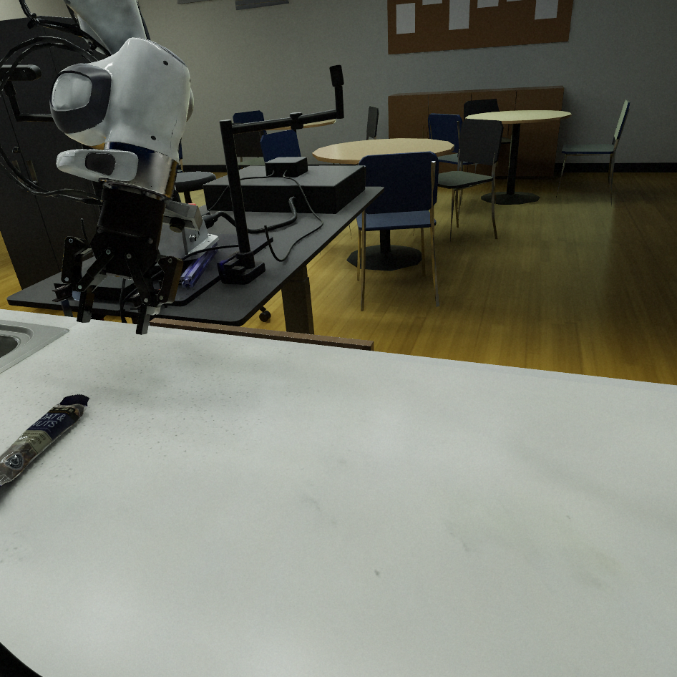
Between the surface at 155,558 and the wrapped snack bar at 11,466, the object deeper in the scene is the wrapped snack bar at 11,466.
The image puts the surface at 135,529 at a depth of 47.1 centimeters.
The surface at 313,481 sits 51.0 centimeters from the camera.
From the lens, the surface at 157,673 is about 35.7 centimeters away.
The extra depth of the surface at 283,180 over the surface at 424,466 is 123.2 centimeters.
Seen from the camera, the surface at 100,290 lies at a depth of 111.2 centimeters.
